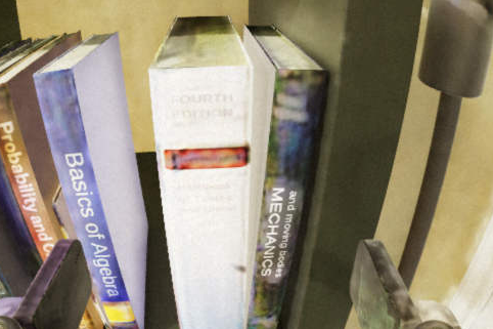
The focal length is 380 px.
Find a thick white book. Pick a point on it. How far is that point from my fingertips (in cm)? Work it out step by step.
Where the fingertips would meet: pixel (219, 241), depth ≈ 13.0 cm
Thick white book: pixel (194, 144), depth ≈ 20.2 cm
Forward = object depth - fingertip depth = 20.2 - 13.0 = 7.2 cm
Right of the fingertips ≈ -1.6 cm
Down from the fingertips ≈ -4.5 cm
Straight-line distance = sqrt(forward^2 + right^2 + down^2) = sqrt(7.2^2 + (-1.6)^2 + (-4.5)^2) = 8.6 cm
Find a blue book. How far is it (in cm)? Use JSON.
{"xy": [111, 187], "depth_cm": 26.2}
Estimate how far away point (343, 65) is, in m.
0.158
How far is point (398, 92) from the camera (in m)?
0.167
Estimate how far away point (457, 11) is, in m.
0.351
